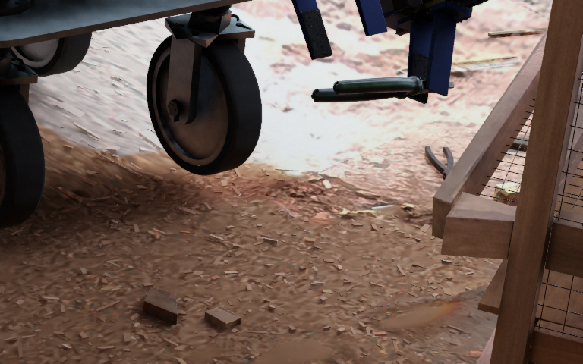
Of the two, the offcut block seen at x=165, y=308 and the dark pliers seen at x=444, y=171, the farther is the dark pliers.
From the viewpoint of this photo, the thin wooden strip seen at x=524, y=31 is 3.15m away.
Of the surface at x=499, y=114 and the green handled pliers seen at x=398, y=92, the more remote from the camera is the green handled pliers seen at x=398, y=92.
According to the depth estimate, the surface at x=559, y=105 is 1.53m from the camera.
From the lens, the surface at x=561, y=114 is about 1.53m away.
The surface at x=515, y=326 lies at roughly 1.61m from the camera.
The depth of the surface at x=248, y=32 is 2.46m.
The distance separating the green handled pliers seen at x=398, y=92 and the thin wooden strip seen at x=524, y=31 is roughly 1.00m.
